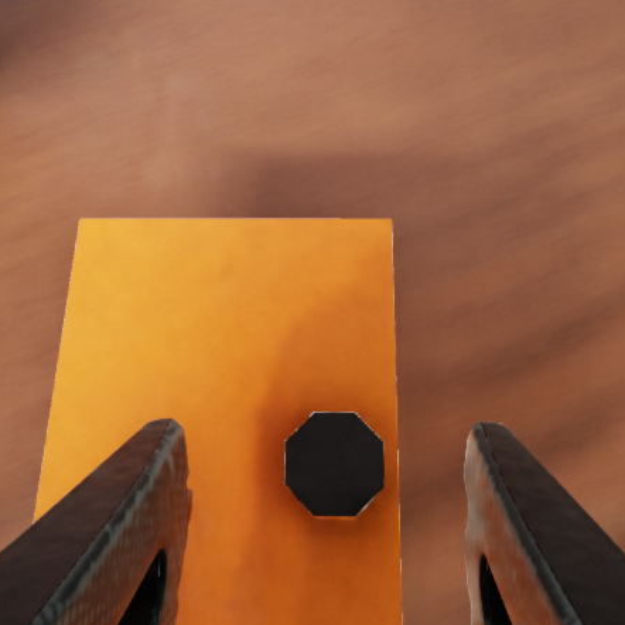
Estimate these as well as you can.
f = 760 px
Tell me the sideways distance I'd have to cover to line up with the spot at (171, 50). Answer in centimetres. 5.0 cm to the left
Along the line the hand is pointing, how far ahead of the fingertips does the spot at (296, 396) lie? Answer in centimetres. approximately 2.7 cm
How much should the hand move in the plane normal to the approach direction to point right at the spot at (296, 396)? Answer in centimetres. 0.5 cm to the left and 1.3 cm down
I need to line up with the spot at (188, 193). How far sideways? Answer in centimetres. 4.0 cm to the left
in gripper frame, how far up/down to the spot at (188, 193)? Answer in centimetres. 1.7 cm down
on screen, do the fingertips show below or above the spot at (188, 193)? below
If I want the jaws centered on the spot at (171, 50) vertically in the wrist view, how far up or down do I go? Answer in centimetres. 1.3 cm up
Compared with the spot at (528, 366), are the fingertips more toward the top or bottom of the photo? bottom
